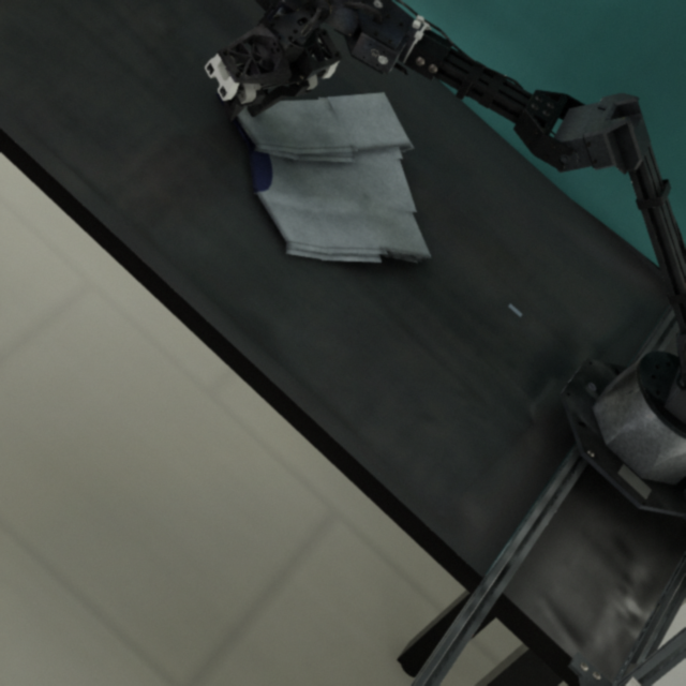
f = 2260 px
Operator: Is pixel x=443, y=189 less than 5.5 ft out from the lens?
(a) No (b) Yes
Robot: a
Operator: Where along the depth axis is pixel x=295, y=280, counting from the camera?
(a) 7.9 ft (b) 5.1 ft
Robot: a
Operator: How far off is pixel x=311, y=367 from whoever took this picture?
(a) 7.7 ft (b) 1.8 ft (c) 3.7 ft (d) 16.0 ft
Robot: a
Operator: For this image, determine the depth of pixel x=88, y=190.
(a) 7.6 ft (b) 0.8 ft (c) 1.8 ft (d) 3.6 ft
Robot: a
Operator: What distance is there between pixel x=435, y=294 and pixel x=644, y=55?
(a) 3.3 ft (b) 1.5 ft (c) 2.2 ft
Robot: b
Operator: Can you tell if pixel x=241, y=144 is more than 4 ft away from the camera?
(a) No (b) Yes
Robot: b
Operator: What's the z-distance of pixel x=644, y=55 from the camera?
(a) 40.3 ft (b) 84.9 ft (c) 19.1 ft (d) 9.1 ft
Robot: d
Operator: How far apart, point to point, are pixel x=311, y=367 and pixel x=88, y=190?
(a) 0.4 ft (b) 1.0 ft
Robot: b
